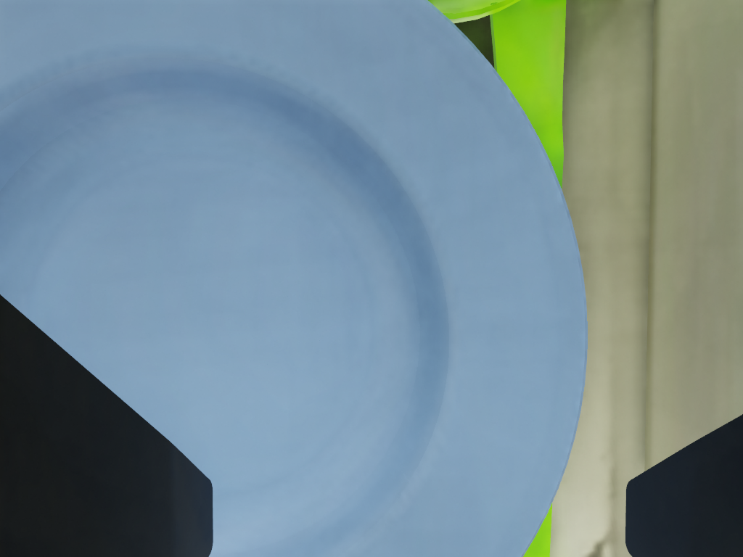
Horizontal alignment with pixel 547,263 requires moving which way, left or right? Right
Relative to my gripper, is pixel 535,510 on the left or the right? Right
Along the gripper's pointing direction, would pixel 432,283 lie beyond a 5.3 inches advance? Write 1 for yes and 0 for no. 0
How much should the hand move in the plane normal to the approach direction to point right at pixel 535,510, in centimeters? 4.3 centimeters to the right / 3.5 centimeters down
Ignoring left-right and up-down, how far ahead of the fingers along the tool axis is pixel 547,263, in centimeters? Roughly 5.8 centimeters
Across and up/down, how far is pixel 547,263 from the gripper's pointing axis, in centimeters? 4.6 centimeters to the right / 4.3 centimeters up
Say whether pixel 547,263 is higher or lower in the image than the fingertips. Higher
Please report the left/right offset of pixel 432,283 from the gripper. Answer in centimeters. 1.2 centimeters to the right
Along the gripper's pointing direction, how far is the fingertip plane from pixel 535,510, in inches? Roughly 2.3 inches
